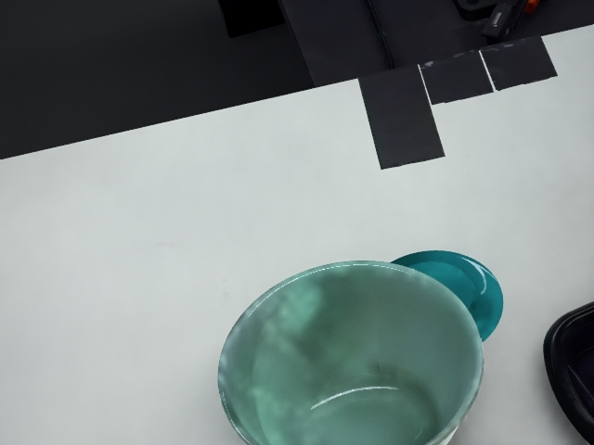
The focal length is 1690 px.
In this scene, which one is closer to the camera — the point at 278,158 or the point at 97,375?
the point at 97,375

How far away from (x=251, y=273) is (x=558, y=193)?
23.4cm

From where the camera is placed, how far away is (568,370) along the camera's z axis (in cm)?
110.8

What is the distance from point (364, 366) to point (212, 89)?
1.427 m

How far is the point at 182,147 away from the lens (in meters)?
1.340

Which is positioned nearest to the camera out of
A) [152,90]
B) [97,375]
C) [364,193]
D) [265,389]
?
[265,389]

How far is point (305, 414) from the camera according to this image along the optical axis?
1.134 meters

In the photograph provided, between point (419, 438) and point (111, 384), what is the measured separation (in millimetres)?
226

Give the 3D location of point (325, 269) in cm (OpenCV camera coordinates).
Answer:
(1.9, 3.1, 111.5)

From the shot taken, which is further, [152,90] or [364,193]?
[152,90]

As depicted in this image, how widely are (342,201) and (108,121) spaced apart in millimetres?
1288

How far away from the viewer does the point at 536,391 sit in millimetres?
1131

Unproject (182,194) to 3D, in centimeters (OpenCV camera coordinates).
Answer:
(-8.9, -2.2, 130.5)

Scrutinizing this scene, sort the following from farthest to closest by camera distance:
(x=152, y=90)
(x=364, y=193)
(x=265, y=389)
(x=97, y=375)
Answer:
1. (x=152, y=90)
2. (x=364, y=193)
3. (x=97, y=375)
4. (x=265, y=389)

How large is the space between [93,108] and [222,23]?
25.0 cm

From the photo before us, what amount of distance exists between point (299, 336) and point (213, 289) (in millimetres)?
127

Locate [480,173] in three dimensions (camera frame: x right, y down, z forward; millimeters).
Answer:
(138, -37, 1273)

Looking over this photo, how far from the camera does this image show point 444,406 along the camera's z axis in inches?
43.43

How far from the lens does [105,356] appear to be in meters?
1.207

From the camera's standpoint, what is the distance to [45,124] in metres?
2.532

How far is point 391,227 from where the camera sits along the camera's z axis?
4.099 ft

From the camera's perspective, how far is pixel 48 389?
1.194 metres
